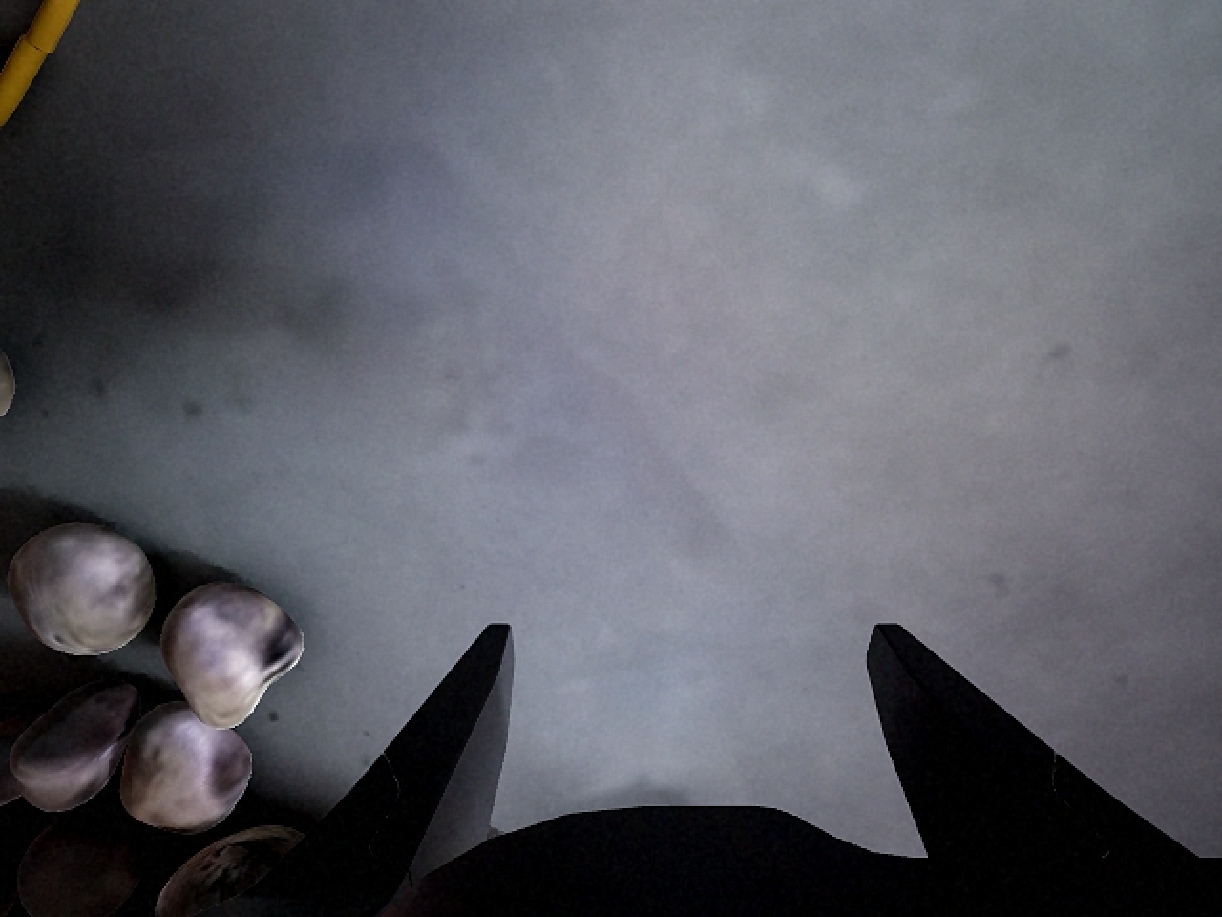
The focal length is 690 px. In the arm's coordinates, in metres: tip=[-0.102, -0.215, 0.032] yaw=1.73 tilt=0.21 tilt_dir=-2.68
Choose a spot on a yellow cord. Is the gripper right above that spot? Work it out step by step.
Yellow cord: pixel (16, 77)
Spot straight below the gripper: (678, 490)
Offset right in the image ≈ -0.170 m
Offset up in the image ≈ 0.110 m
Image right, in the arm's axes = (cos(yaw), sin(yaw)) = (cos(1.73), sin(1.73)) = (-0.159, 0.987)
Image up, in the arm's axes = (-sin(yaw), cos(yaw)) = (-0.987, -0.159)
Move = offset right × image right + offset up × image up = -0.170 × (-0.159, 0.987) + 0.110 × (-0.987, -0.159) = (-0.082, -0.185) m
Goal = tip + move = (-0.102, -0.215) + (-0.082, -0.185) = (-0.184, -0.400) m
Distance to move = √((-0.082)² + (-0.185)²) = 0.202 m
Lined up (within 0.02 m)? 0.202 ≥ 0.02, so no
